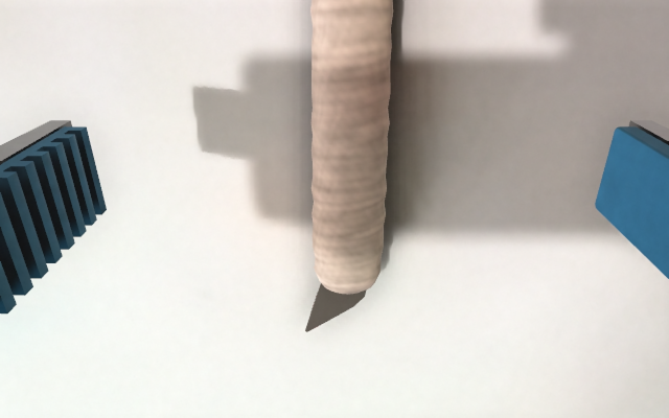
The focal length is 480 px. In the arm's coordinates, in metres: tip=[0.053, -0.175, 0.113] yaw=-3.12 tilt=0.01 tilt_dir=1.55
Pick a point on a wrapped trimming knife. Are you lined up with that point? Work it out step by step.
Wrapped trimming knife: pixel (363, 65)
Going straight down, the gripper lands at: (346, 126)
Error right in the picture ≈ 0.003 m
Error up in the picture ≈ 0.014 m
Picture right, in the arm's axes = (cos(yaw), sin(yaw)) = (cos(-3.12), sin(-3.12)) = (-1.000, -0.022)
Picture up, in the arm's axes = (-sin(yaw), cos(yaw)) = (0.022, -1.000)
Move = error right × picture right + error up × picture up = 0.003 × (-1.000, -0.022) + 0.014 × (0.022, -1.000) = (-0.003, -0.014) m
New position = tip + move = (0.053, -0.175) + (-0.003, -0.014) = (0.050, -0.189) m
Distance to move = √((-0.003)² + (-0.014)²) = 0.014 m
Lined up (within 0.02 m)? 0.014 < 0.02, so yes
